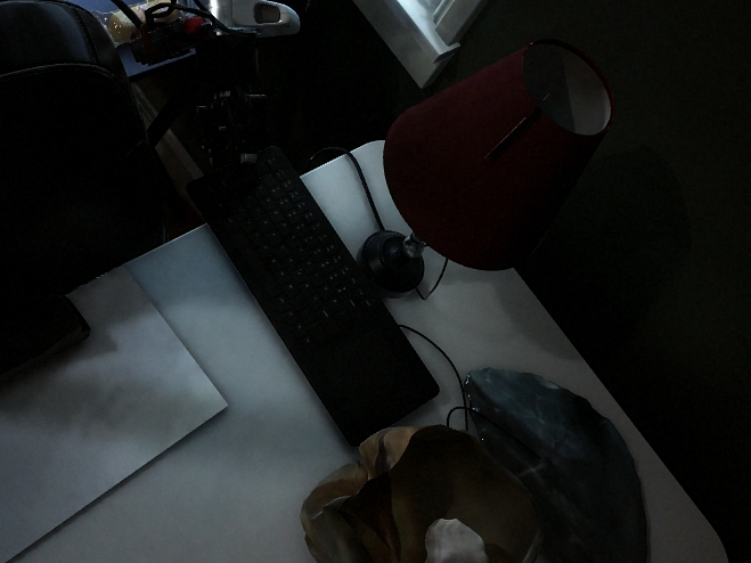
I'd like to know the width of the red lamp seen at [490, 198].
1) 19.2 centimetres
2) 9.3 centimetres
1) 19.2 centimetres
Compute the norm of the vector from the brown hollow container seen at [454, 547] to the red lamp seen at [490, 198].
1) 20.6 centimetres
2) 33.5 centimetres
2) 33.5 centimetres
